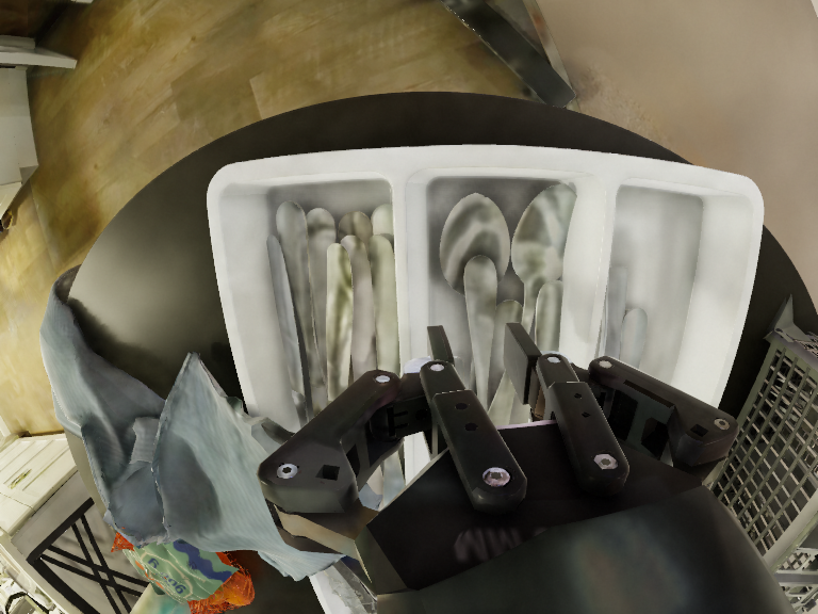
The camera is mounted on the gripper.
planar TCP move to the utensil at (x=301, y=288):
9.1 cm left, 1.2 cm up.
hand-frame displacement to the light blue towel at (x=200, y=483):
18.9 cm left, 13.4 cm down, 2.4 cm forward.
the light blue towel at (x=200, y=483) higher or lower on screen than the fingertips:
Lower.
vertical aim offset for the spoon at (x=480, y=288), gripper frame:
1.6 cm up.
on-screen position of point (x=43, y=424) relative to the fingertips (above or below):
Below.
